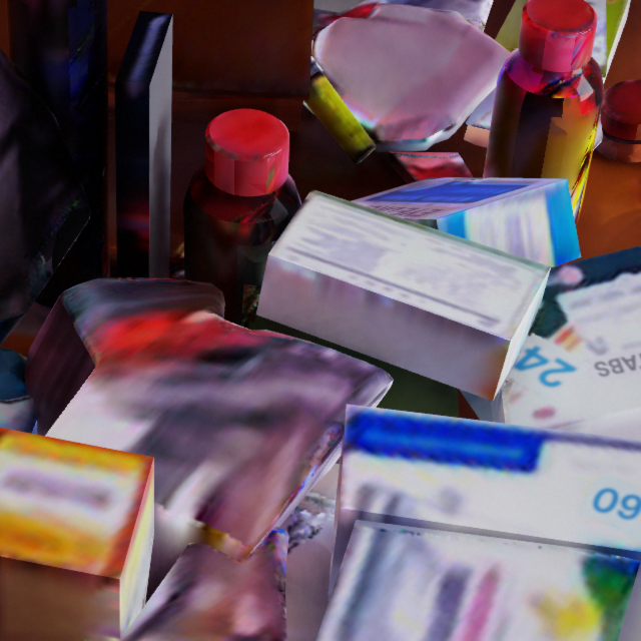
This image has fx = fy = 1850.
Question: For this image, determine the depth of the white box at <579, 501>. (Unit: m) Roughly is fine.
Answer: 0.55 metres

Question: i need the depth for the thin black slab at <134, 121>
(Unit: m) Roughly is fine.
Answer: 0.62 metres

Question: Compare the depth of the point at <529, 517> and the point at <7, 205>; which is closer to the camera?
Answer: the point at <529, 517>

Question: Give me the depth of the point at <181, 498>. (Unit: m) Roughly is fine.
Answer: 0.56 metres

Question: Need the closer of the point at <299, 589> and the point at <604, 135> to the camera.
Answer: the point at <299, 589>

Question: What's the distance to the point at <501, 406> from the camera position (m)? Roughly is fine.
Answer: 0.61 metres

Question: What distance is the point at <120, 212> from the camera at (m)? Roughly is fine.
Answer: 0.65 metres

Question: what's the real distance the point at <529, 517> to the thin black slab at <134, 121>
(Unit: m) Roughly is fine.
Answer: 0.19 metres

